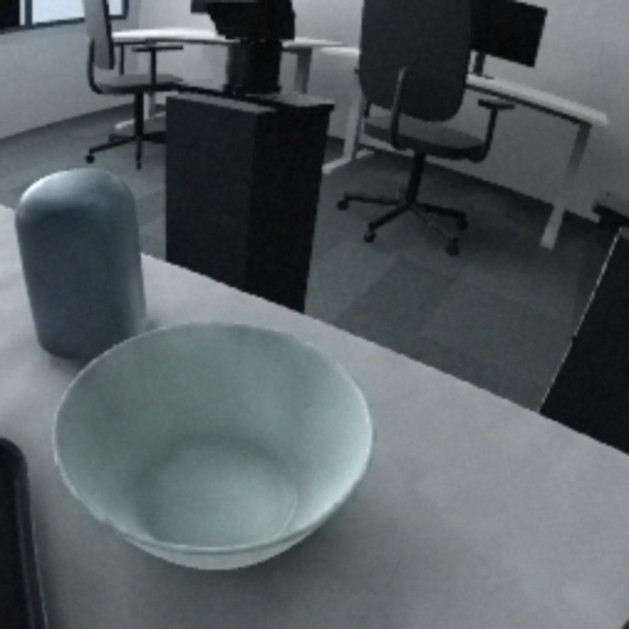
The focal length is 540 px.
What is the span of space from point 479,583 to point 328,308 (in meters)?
1.58

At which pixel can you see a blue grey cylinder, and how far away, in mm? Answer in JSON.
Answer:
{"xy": [95, 300], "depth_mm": 273}

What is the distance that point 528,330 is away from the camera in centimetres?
184.1

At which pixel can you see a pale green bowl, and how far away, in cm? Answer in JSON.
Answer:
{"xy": [189, 424], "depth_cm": 23.5}

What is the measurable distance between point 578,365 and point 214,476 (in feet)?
1.14

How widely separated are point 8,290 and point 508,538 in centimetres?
35.8

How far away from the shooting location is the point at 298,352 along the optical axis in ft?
0.75

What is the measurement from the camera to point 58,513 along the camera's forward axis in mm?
200

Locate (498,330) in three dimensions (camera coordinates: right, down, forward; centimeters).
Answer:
(64.7, 4.4, 180.7)

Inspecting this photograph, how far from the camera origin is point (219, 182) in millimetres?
593

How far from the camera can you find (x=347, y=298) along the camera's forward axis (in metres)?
1.85

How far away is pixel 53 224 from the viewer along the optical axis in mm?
246

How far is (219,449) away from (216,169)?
424 millimetres

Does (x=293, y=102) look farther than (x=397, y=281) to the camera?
No

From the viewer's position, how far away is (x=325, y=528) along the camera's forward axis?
0.700 ft

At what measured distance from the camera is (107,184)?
26.5 cm

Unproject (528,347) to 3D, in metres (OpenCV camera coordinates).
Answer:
(0.736, 0.099, 1.740)
